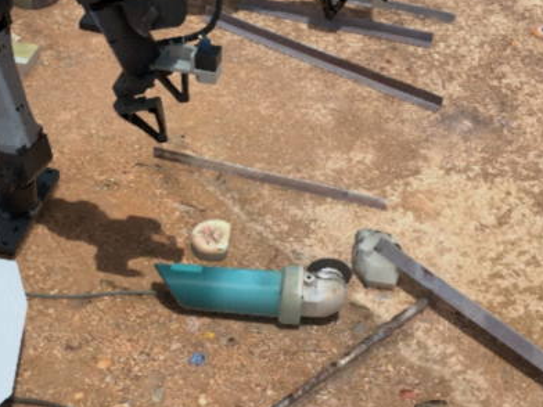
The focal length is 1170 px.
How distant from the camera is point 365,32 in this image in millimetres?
2374

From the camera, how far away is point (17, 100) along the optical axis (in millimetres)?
1743

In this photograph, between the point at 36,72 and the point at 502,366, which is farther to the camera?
the point at 36,72

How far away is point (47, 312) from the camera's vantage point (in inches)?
69.83

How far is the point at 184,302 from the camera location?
1.765 m

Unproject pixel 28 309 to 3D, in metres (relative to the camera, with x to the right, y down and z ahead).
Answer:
(-0.369, 0.161, 1.775)

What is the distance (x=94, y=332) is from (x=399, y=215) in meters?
0.565

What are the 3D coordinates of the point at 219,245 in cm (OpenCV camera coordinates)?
(-8.3, 6.7, 186.2)

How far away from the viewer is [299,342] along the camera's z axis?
1.766 metres

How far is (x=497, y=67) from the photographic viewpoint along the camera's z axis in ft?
7.626

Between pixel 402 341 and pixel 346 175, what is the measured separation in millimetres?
382

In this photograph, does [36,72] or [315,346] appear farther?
[36,72]

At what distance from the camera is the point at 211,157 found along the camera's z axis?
6.765 ft

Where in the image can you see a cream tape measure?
(202, 247)

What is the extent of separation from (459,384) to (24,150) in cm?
74.4

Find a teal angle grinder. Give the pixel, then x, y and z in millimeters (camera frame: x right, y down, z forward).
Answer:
[309,299], at (57, 145, 1751)

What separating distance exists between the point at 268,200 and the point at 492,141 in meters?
0.457

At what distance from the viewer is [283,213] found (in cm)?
196.9

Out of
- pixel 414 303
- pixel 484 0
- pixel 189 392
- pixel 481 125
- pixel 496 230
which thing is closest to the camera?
pixel 189 392
